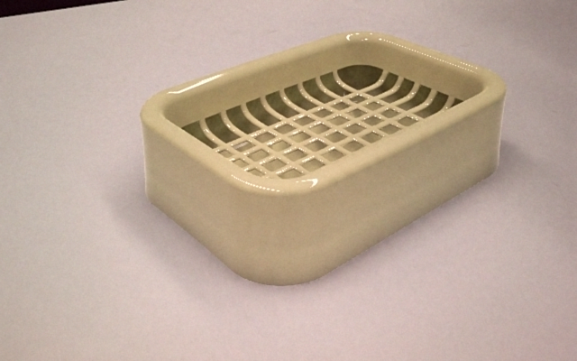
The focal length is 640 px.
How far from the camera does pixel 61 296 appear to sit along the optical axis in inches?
7.42

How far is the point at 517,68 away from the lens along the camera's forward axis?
1.078 feet

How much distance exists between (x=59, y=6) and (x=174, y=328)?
1313 mm

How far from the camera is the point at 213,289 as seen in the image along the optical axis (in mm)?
190

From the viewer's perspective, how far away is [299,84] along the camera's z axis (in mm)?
264

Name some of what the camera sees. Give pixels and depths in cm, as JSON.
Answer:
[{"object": "light green soap dish", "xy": [436, 153], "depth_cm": 21.1}]

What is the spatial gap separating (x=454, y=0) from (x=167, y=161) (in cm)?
28.9

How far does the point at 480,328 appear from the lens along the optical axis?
0.176 metres

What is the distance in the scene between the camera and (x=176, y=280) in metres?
0.194

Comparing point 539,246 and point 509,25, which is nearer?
point 539,246

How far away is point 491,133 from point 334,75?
0.075m

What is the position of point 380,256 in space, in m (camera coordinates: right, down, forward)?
(0.029, 0.024, 0.202)

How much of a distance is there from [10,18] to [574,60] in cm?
33.8

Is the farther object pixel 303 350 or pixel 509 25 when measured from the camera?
pixel 509 25

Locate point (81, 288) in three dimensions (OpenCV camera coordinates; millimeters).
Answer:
(-62, 32, 191)

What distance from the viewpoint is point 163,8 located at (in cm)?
41.8

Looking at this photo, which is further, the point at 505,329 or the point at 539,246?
the point at 539,246

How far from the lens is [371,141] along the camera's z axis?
10.28 inches
